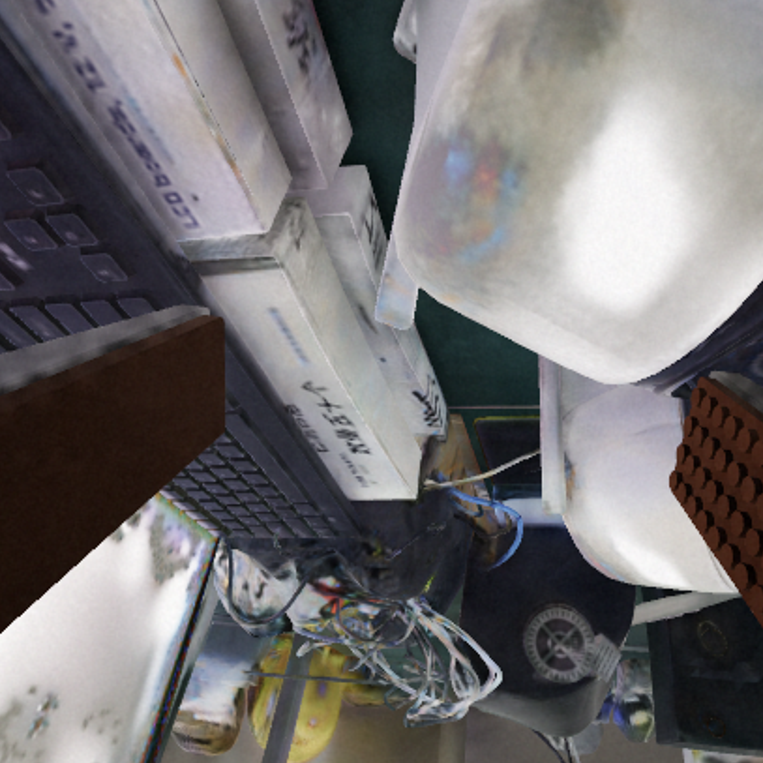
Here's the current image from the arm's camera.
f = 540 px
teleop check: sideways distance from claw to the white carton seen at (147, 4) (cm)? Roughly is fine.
10 to the left
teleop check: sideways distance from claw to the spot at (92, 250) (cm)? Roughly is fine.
15 to the left
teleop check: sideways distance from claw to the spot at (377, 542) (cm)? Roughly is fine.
8 to the left
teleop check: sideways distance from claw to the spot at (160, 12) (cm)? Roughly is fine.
10 to the left
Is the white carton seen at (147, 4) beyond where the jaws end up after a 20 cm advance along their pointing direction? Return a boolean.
false
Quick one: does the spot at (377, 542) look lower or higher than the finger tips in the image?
lower
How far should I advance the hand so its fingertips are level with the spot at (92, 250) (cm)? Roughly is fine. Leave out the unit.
13
